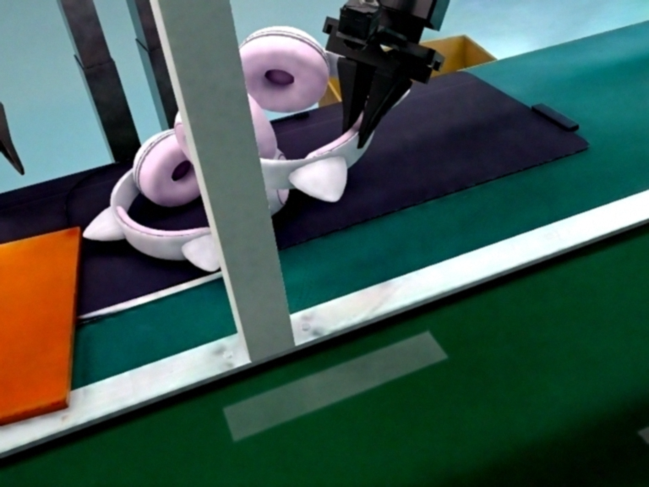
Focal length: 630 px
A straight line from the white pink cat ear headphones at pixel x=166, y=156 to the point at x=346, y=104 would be 24.6 centimetres long.
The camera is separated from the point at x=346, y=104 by 56.3 centimetres.
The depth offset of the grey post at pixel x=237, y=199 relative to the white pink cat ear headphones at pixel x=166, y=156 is -25.5 centimetres.
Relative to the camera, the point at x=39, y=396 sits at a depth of 52.8 centimetres.
